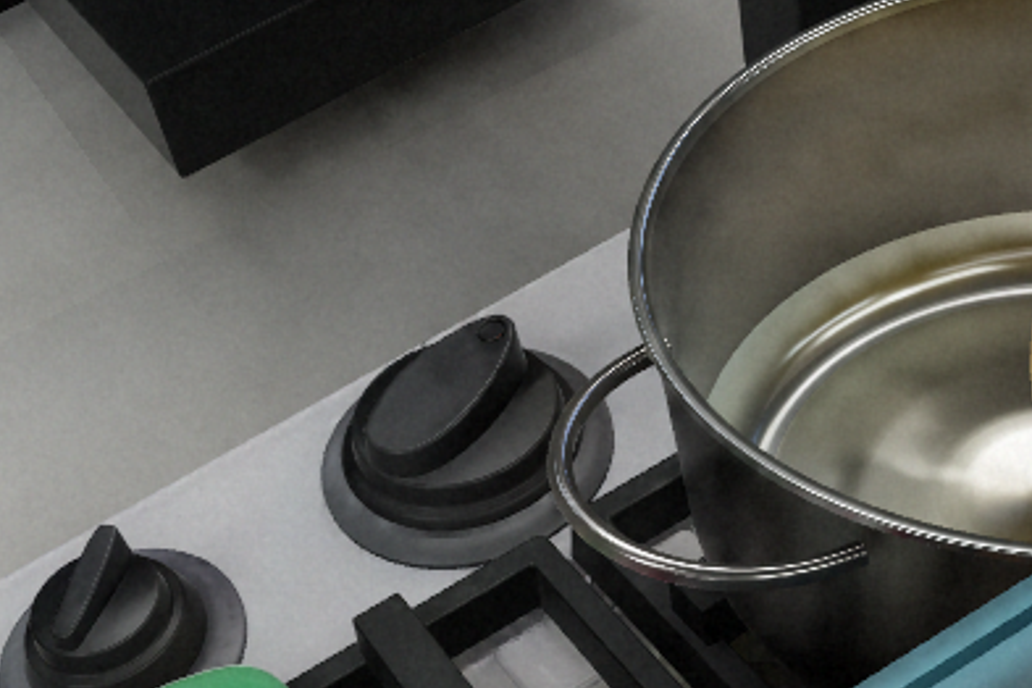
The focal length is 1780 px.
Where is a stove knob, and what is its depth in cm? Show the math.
Pixel: (445, 471)
Opposite edges: (352, 488), (566, 381)
Size in the image = sqrt((566 - 352)^2 + (488 - 381)^2) = 239 px
Real size: about 4.9 cm
Depth = focal length * real size / size in the image = 1780 * 4.9 / 239 = 36.5 cm
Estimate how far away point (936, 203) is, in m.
0.33
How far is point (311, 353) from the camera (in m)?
1.29
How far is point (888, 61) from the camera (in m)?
0.30
